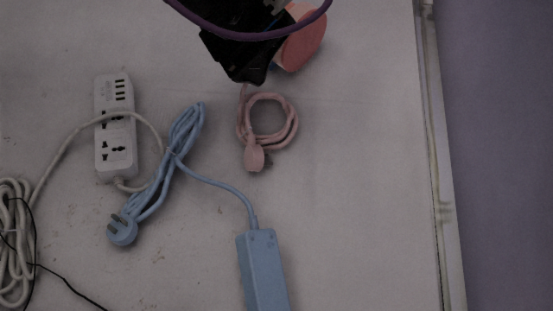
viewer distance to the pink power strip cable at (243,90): 0.671 m
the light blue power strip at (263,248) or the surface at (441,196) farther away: the surface at (441,196)
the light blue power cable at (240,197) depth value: 0.590 m
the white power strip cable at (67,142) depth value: 0.669 m
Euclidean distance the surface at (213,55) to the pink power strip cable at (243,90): 0.106 m
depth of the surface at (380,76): 0.762 m
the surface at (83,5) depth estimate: 0.813 m
